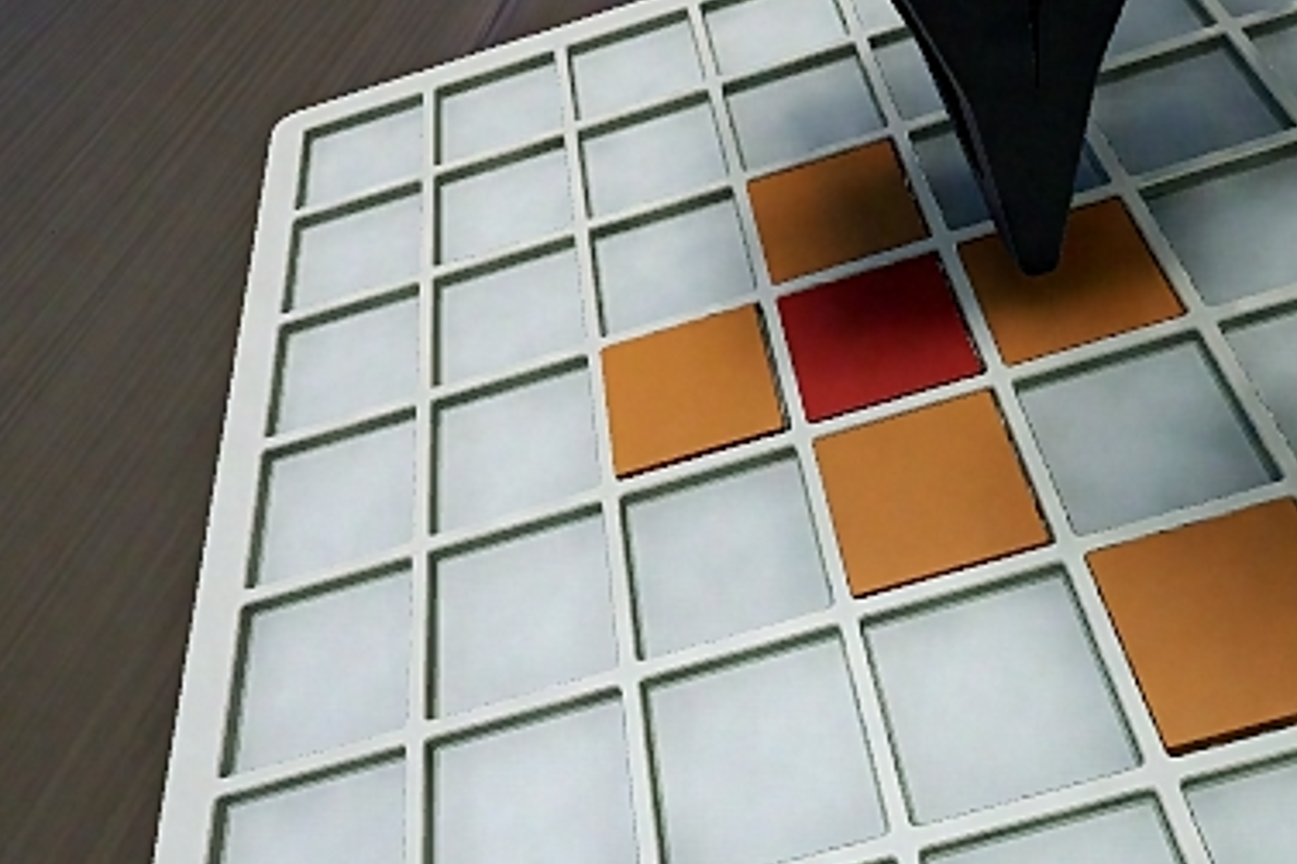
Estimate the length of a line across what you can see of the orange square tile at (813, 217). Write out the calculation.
Physical size ≈ 2.5 cm
Opposite edges: (760, 234), (907, 189)
Size in pixels = √((907 - 760)² + (234 - 189)²) = 154 px
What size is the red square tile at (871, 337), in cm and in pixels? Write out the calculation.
Physical size ≈ 2.5 cm
Opposite edges: (791, 361), (956, 313)
Size in pixels = √((956 - 791)² + (361 - 313)²) = 172 px
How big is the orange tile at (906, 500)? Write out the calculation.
Physical size ≈ 2.5 cm
Opposite edges: (833, 521), (1018, 468)
Size in pixels = √((1018 - 833)² + (521 - 468)²) = 192 px
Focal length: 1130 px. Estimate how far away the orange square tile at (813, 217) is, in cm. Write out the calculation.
Depth = focal length · physical size / size in pixels = 1130 · 2.5 / 154 = 18.3 cm
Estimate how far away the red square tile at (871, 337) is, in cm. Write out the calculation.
Depth = focal length · physical size / size in pixels = 1130 · 2.5 / 172 = 16.4 cm
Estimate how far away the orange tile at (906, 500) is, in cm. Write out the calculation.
Depth = focal length · physical size / size in pixels = 1130 · 2.5 / 192 = 14.7 cm
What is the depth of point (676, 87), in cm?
22.2
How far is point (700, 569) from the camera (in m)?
0.155
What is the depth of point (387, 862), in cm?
14.0
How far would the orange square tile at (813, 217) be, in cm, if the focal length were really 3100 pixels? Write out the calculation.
Depth = focal length · physical size / size in pixels = 3100 · 2.5 / 154 = 50.3 cm
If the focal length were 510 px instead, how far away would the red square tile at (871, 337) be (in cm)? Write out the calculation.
Depth = focal length · physical size / size in pixels = 510 · 2.5 / 172 = 7.4 cm
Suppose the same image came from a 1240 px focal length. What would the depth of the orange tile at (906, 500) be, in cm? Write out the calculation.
Depth = focal length · physical size / size in pixels = 1240 · 2.5 / 192 = 16.1 cm
